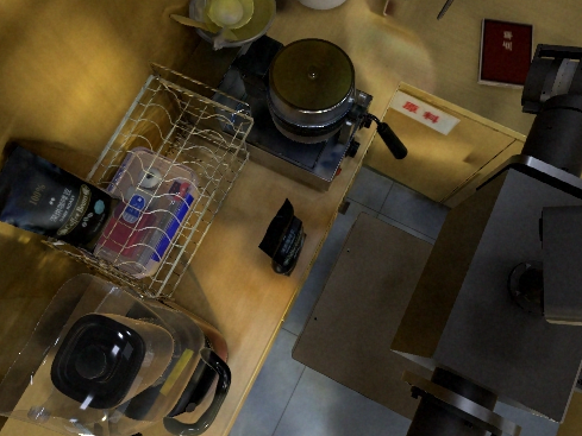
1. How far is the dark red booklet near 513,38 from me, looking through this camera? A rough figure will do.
about 1.26 meters
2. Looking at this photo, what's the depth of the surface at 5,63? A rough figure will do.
about 0.59 meters
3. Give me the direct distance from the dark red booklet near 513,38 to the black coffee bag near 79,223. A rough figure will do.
about 1.22 meters
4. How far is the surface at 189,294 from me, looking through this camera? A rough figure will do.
about 1.10 meters
